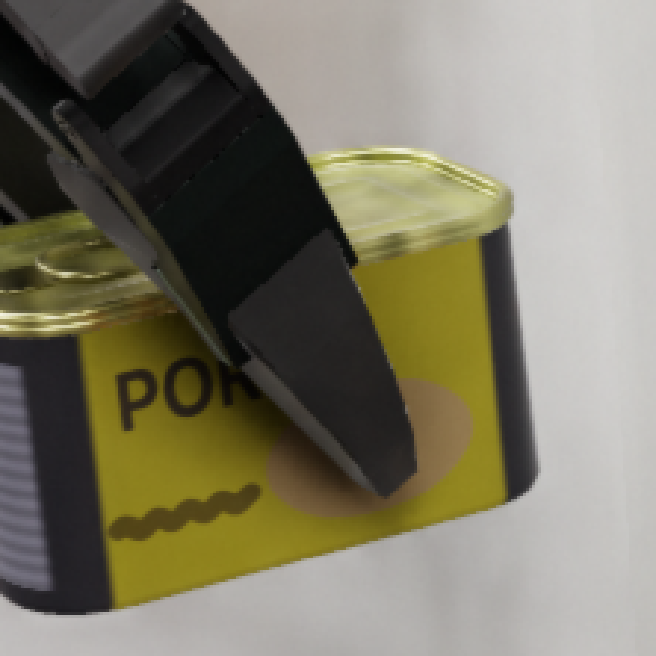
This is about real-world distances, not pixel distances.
The direct distance between the spot at pixel x=240, y=601 and the spot at pixel x=66, y=562 works out to 0.9 m.
In the depth comparison of the spot at pixel x=627, y=13 and the spot at pixel x=338, y=421, the closer one is the spot at pixel x=338, y=421.
In this image, the depth of the spot at pixel x=536, y=261 is roughly 1.4 m.
The distance between the lens and the spot at pixel x=267, y=22 is 1.5 m.
